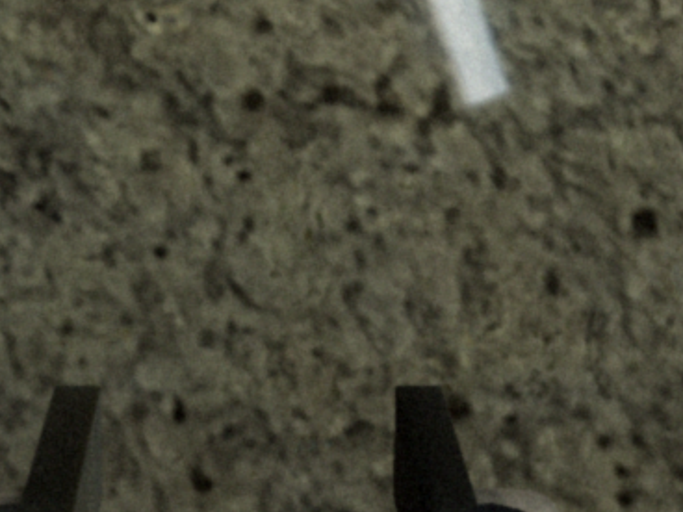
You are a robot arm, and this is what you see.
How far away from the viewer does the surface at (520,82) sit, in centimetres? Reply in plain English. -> Looks like 38.0cm.
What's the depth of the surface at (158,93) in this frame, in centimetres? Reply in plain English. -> The depth is 35.1cm.
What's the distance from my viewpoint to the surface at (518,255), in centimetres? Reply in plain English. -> Roughly 38.2cm.
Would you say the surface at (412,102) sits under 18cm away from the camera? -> No
